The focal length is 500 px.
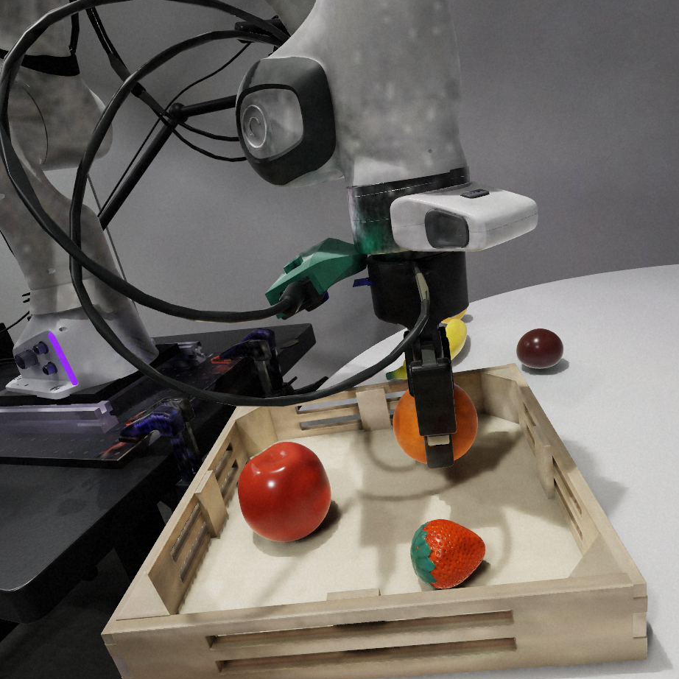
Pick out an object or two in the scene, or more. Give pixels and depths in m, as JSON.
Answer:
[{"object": "large red fruit", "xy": [302, 496], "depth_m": 0.373}, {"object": "plum", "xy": [532, 354], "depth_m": 0.574}, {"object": "red strawberry", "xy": [441, 542], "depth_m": 0.312}]

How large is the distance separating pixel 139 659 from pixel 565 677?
241 mm

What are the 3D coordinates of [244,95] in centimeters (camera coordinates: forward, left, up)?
(35.9, 6.8, 17.6)

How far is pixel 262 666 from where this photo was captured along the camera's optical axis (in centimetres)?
29.1

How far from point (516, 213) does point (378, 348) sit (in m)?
0.478

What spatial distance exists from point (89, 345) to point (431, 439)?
19.74 inches

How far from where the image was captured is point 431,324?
0.356 meters

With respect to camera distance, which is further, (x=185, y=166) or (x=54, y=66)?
(x=185, y=166)

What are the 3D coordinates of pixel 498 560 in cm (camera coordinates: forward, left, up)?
(33.5, -10.9, -15.1)

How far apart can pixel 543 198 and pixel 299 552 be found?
122.1 cm

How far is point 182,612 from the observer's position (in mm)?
352

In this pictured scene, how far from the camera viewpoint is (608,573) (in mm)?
253

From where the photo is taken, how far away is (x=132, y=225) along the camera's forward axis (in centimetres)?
181.5

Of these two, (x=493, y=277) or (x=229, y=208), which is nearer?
(x=493, y=277)

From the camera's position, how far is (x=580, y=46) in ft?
3.811

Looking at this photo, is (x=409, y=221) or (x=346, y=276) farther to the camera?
(x=346, y=276)

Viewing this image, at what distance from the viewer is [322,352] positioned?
1.739 metres

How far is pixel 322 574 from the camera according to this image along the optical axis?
0.358m
